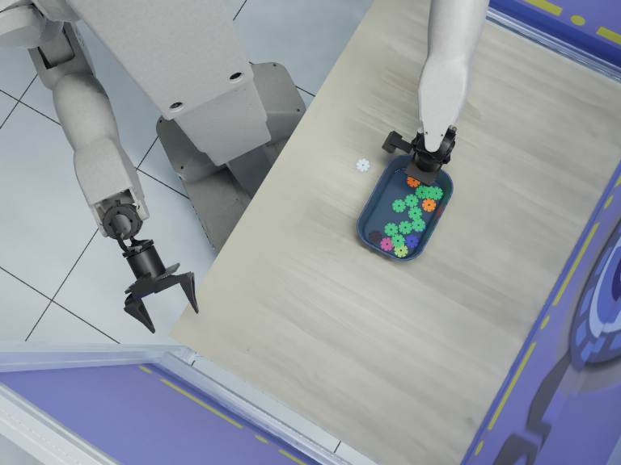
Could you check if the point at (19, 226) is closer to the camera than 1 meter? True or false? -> False.
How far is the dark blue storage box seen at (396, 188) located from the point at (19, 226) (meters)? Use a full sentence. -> A string stretched from the dark blue storage box seen at (396, 188) to the point at (19, 226) would measure 1.61 meters.
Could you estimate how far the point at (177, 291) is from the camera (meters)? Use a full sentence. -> The image puts the point at (177, 291) at a depth of 2.24 meters.
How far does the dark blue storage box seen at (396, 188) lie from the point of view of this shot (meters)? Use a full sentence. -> From the look of it, the dark blue storage box seen at (396, 188) is 1.48 meters from the camera.
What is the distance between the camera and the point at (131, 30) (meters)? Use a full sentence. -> The camera is separated from the point at (131, 30) by 0.82 meters.
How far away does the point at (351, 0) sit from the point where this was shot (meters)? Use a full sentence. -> Measured from the camera, the point at (351, 0) is 2.42 meters away.
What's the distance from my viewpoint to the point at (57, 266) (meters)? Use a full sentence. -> The distance between the camera and the point at (57, 266) comes out to 2.30 meters.
